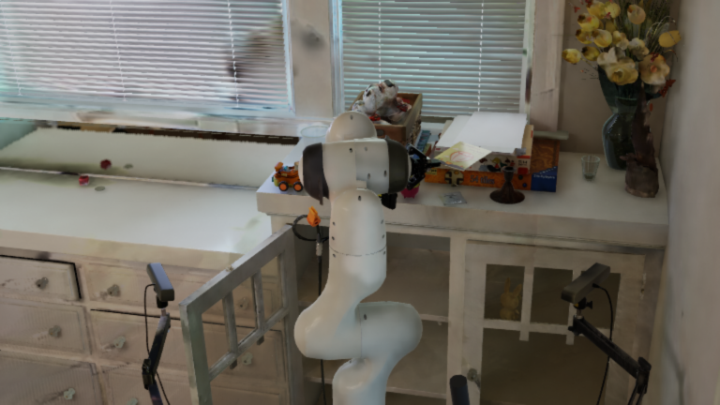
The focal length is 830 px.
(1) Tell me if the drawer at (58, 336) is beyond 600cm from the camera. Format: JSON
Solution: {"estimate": false}
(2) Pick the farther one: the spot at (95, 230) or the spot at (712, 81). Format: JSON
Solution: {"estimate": "spot at (95, 230)"}
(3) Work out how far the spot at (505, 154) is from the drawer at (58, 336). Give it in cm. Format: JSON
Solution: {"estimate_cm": 163}
